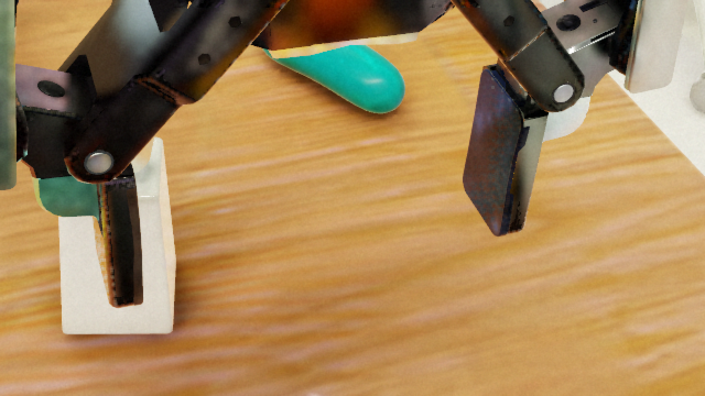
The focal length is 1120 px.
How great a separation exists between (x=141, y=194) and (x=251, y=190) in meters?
0.095

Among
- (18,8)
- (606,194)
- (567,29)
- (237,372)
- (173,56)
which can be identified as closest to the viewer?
(173,56)

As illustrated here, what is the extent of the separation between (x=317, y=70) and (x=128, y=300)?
232 millimetres

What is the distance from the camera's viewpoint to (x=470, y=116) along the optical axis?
0.463 meters

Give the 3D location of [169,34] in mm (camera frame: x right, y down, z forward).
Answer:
(-33, -29, 198)

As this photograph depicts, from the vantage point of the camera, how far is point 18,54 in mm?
469

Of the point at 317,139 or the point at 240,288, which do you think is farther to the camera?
the point at 317,139

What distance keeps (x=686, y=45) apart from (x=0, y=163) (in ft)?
6.228

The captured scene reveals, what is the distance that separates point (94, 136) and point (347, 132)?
246 mm

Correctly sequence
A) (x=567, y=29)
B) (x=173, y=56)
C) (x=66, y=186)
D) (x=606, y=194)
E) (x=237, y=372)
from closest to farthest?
(x=173, y=56) < (x=66, y=186) < (x=567, y=29) < (x=237, y=372) < (x=606, y=194)

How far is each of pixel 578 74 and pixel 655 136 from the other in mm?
237

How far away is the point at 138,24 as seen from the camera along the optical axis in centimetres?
20.8

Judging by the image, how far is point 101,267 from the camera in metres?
0.246

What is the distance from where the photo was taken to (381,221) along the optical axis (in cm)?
40.9

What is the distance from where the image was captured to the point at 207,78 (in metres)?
0.202

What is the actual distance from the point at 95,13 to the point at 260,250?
167 millimetres

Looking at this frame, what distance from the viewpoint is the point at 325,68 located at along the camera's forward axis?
45.4 cm

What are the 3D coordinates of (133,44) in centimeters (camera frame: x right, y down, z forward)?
(-4.0, -2.8, 20.6)

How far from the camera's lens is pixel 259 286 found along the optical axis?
1.245 feet

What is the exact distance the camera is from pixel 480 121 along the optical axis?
266 mm

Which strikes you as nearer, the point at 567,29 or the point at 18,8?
the point at 567,29

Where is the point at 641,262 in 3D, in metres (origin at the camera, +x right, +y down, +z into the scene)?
(0.105, 0.023, 0.405)

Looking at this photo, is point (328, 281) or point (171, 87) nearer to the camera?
point (171, 87)
